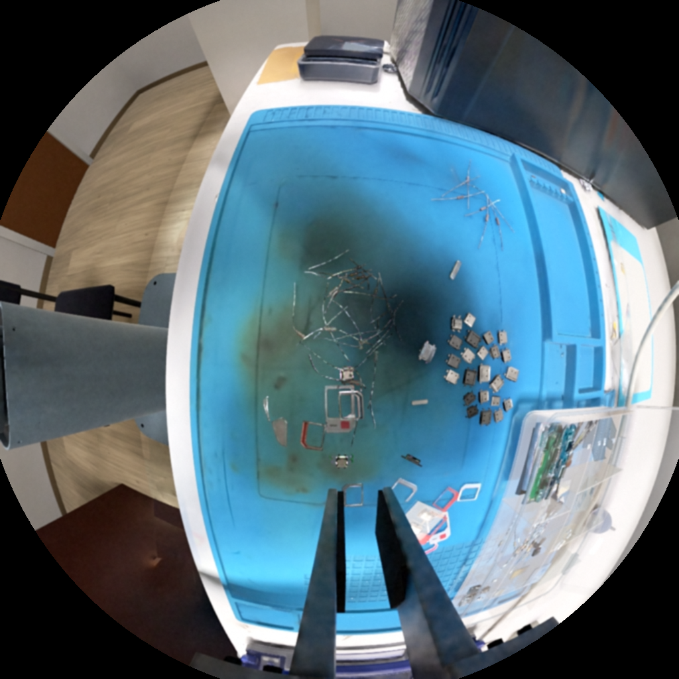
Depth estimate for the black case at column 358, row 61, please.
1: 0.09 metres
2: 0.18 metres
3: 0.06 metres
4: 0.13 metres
4
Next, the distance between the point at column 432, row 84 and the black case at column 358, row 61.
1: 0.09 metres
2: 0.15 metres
1
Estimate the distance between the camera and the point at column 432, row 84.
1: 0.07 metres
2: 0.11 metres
2
